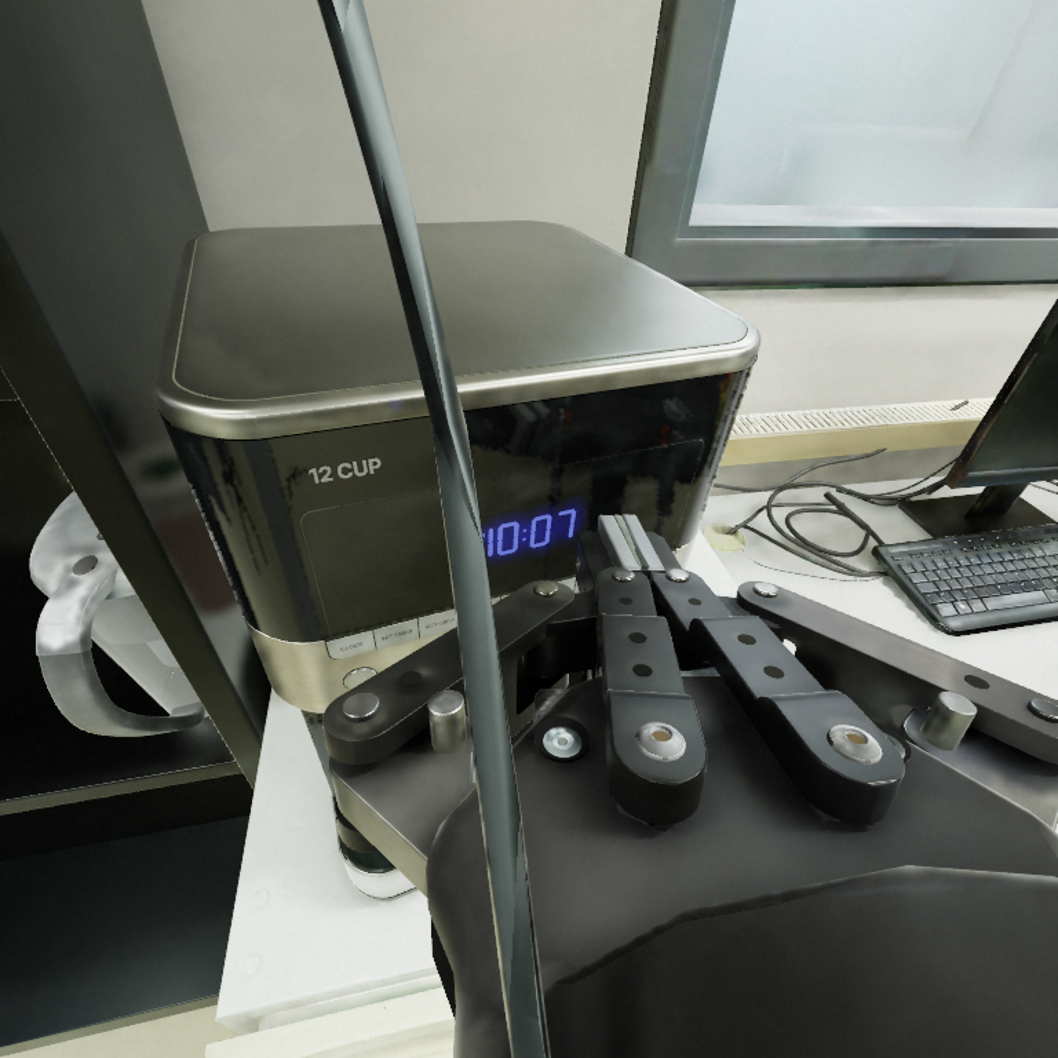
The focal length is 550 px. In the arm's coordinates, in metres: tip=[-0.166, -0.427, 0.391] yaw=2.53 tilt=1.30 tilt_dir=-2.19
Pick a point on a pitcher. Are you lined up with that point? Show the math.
Pitcher: pixel (62, 656)
Where the gripper would land if it went straight down: (545, 890)
Error right in the image ~ -0.348 m
Error up in the image ~ 0.124 m
Image right, in the arm's axes = (cos(yaw), sin(yaw)) = (cos(2.53), sin(2.53)) = (-0.819, 0.574)
Image up, in the arm's axes = (-sin(yaw), cos(yaw)) = (-0.574, -0.819)
Move = error right * image right + error up * image up = -0.348 * (-0.819, 0.574) + 0.124 * (-0.574, -0.819) = (0.214, -0.301) m
Goal = tip + move = (-0.166, -0.427) + (0.214, -0.301) = (0.048, -0.728) m
Distance to move = sqrt(0.214**2 + (-0.301)**2) = 0.369 m
Lined up (within 0.02 m)? 0.369 >= 0.02, so no
